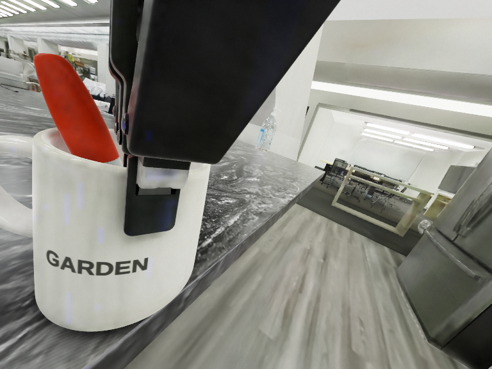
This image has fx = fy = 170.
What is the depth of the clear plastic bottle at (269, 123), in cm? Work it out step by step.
True span ≈ 30.3 cm
Opposite edges: (261, 150), (275, 108)
Apparent span = sqrt((275 - 261)^2 + (150 - 108)^2) = 44 px
Distance from the camera = focal length * true span / apparent span = 170 * 30.3 / 44 = 117.1 cm
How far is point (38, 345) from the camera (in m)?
0.09
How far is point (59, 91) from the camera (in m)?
0.08
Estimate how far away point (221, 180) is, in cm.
40.5
